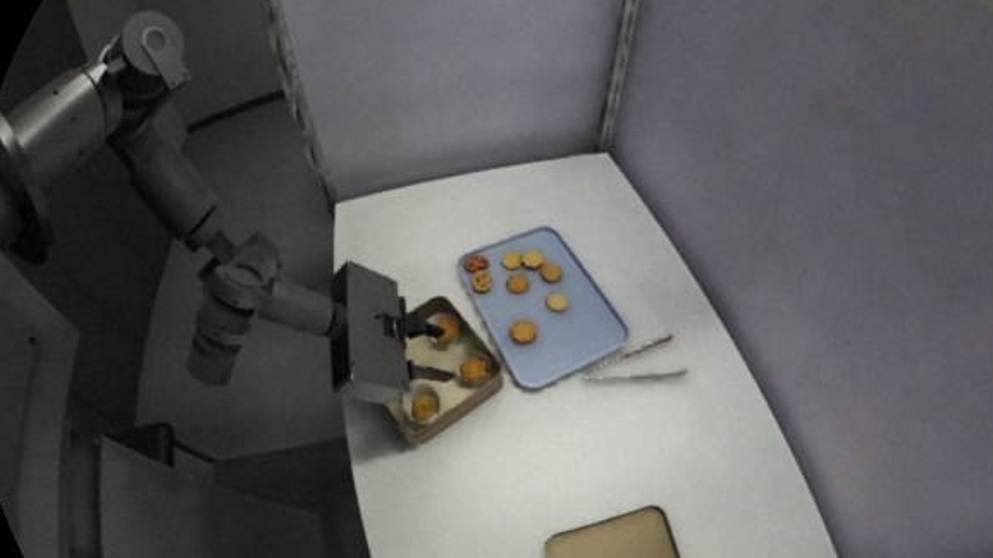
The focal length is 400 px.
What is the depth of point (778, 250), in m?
0.570
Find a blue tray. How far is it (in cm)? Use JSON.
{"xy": [561, 338], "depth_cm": 68.8}
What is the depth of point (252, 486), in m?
0.742
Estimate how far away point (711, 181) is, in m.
0.687
